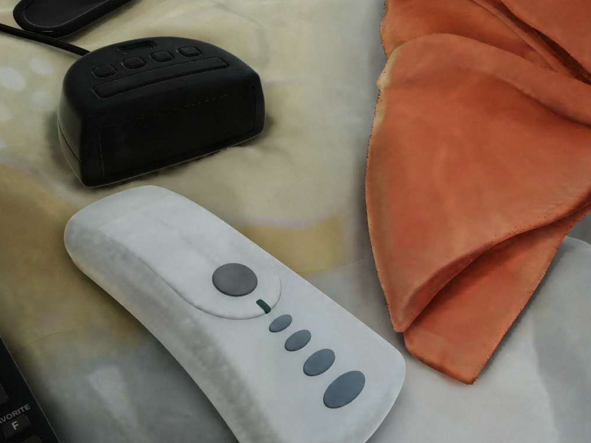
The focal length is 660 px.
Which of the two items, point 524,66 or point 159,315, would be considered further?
point 524,66

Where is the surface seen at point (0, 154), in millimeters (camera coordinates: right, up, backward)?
(-131, 30, -292)

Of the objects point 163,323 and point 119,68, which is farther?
point 119,68

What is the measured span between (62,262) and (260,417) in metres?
0.11

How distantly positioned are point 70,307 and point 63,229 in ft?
0.12

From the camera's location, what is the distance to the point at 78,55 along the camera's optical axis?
0.37 metres

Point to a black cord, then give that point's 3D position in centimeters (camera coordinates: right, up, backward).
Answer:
(68, 45), at (-12.4, 9.6, -35.8)

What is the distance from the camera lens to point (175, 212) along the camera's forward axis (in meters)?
0.24

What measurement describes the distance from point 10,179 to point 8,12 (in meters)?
0.16

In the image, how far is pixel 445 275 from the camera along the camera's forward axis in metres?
0.27

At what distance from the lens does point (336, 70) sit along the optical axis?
394 millimetres

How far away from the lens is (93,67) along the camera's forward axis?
1.022 ft

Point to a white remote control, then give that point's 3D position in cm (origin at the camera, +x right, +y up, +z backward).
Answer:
(216, 278), at (-2.6, -1.9, -21.8)

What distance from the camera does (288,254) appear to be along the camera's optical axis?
28.4cm

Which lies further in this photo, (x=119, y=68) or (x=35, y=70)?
(x=35, y=70)

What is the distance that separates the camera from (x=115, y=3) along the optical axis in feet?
1.29

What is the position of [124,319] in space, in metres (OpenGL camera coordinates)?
(-0.065, -0.037, -0.250)

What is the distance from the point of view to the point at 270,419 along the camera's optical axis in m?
0.19

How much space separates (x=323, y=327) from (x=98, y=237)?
0.09 m
